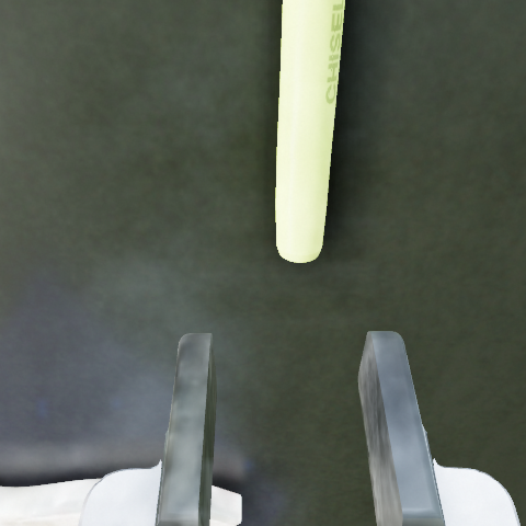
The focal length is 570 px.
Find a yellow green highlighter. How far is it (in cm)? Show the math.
Pixel: (301, 48)
Endpoints: (278, 128), (332, 132)
Apparent span = sqrt((332 - 278)^2 + (132 - 128)^2) = 54 px
True span ≈ 1.3 cm
Distance from the camera = focal length * true span / apparent span = 570 * 1.3 / 54 = 13.7 cm
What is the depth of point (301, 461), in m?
0.21
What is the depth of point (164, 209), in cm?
16.0
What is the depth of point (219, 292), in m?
0.17
